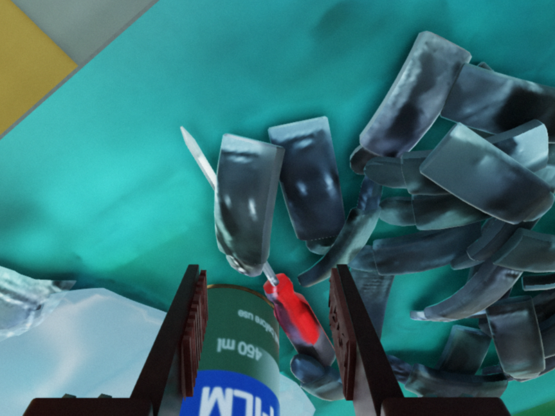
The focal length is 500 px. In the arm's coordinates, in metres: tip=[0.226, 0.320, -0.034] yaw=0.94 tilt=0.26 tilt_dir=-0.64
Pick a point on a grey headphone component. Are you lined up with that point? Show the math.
Grey headphone component: pixel (234, 193)
Spot straight below the gripper: (268, 203)
Offset right in the image ~ -0.017 m
Offset up in the image ~ 0.003 m
Image right, in the arm's axes = (cos(yaw), sin(yaw)) = (cos(0.94), sin(0.94)) = (0.590, 0.808)
Image up, in the arm's axes = (-sin(yaw), cos(yaw)) = (-0.808, 0.590)
Move = offset right * image right + offset up * image up = -0.017 * (0.590, 0.808) + 0.003 * (-0.808, 0.590) = (-0.012, -0.012) m
New position = tip + move = (0.226, 0.320) + (-0.012, -0.012) = (0.214, 0.308) m
Length of the move = sqrt((-0.012)**2 + (-0.012)**2) = 0.017 m
Lined up (within 0.02 m)? 0.017 < 0.02, so yes
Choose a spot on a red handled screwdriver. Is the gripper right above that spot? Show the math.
Red handled screwdriver: pixel (289, 308)
Spot straight below the gripper: (268, 203)
Offset right in the image ~ 0.012 m
Offset up in the image ~ -0.079 m
Image right, in the arm's axes = (cos(yaw), sin(yaw)) = (cos(0.94), sin(0.94)) = (0.590, 0.808)
Image up, in the arm's axes = (-sin(yaw), cos(yaw)) = (-0.808, 0.590)
Move = offset right * image right + offset up * image up = 0.012 * (0.590, 0.808) + (-0.079) * (-0.808, 0.590) = (0.071, -0.037) m
New position = tip + move = (0.226, 0.320) + (0.071, -0.037) = (0.297, 0.283) m
Length of the move = sqrt(0.071**2 + (-0.037)**2) = 0.080 m
Lined up (within 0.02 m)? 0.080 >= 0.02, so no
